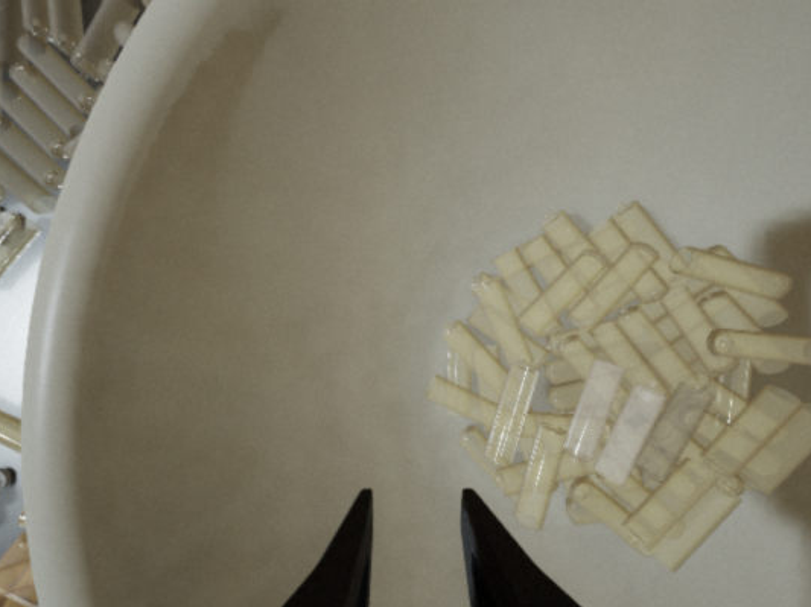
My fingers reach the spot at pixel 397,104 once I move 0.6 cm left, 12.2 cm up and 7.4 cm forward.
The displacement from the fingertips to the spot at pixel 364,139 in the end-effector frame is 1.9 cm left, 10.9 cm up and 7.0 cm forward.
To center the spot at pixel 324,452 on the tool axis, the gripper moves 3.9 cm left and 2.4 cm down.
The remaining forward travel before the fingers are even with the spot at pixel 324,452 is 5.0 cm.
